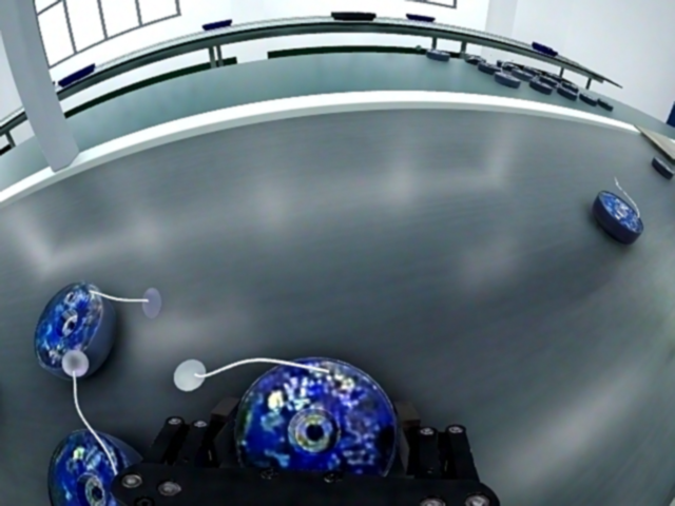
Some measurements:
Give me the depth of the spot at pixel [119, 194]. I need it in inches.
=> 9.5in
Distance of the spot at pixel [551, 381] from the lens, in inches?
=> 4.9in
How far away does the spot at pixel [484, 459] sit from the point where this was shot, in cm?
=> 10.3cm
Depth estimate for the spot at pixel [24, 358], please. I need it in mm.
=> 119mm
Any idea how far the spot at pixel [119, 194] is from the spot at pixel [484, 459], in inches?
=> 14.2in
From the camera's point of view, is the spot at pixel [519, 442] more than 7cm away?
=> Yes
